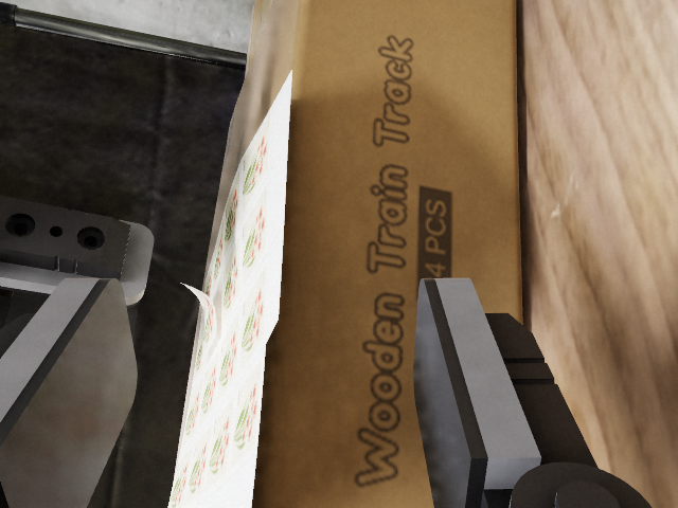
Prompt: What direction, left or right, puts the gripper in line with the postage stamp at (x=208, y=318)? Tell me briefly.
Response: Left, judging by the image.

Prompt: What direction, left or right, puts the gripper in line with pixel (x=666, y=277)? Tell me briefly.
Response: Right, judging by the image.

Prompt: What direction, left or right, puts the gripper in line with pixel (x=358, y=74)? Tell me briefly.
Response: Right, judging by the image.

Prompt: Hey, is pixel (x=282, y=458) within 3cm of your fingertips right now? Reply YES or NO.
Response: NO.

